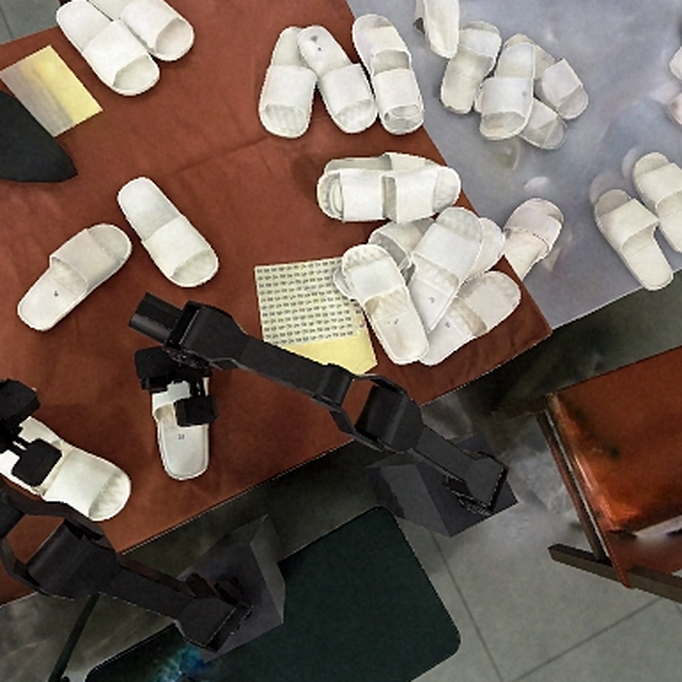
The distance from the camera to the size label sheet near (286, 319) is 103 cm.
The camera is separated from the point at (376, 434) by 68 cm.
Relative to the camera, the white slipper near (57, 286) sits at a depth of 100 cm.
From the point at (84, 61) to the point at (656, 527) it is 165 cm.
The distance from the camera to the point at (349, 68) is 111 cm.
